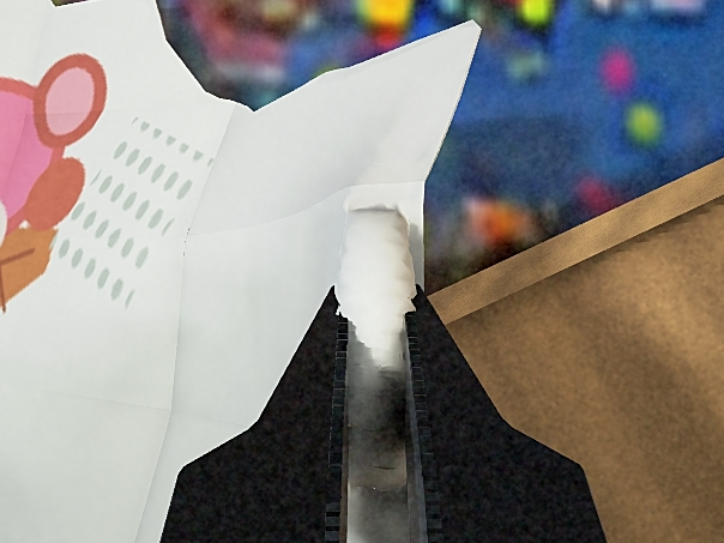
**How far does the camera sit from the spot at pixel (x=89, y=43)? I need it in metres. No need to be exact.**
0.20 meters

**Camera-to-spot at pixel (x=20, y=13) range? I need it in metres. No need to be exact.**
0.21 meters

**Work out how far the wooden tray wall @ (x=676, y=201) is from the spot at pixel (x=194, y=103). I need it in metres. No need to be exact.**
0.12 meters

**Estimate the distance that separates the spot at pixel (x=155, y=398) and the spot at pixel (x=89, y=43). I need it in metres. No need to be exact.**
0.11 meters

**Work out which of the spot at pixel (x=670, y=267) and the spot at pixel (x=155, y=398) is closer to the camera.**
the spot at pixel (x=155, y=398)

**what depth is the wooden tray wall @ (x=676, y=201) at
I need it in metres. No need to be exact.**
0.17 meters

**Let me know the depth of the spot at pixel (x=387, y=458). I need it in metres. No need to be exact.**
0.08 meters

